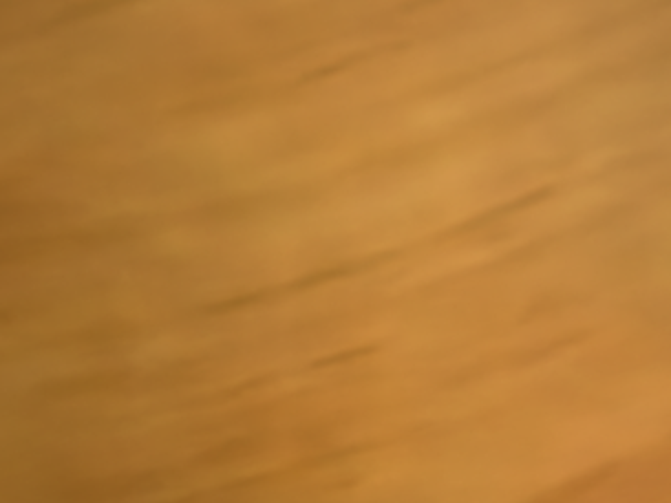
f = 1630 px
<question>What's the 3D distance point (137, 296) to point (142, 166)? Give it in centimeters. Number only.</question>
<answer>1.4</answer>
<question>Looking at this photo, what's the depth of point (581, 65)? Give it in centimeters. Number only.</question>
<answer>15.6</answer>
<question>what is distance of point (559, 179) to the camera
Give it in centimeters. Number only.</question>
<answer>16.1</answer>
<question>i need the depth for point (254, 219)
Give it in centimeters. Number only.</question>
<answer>16.0</answer>
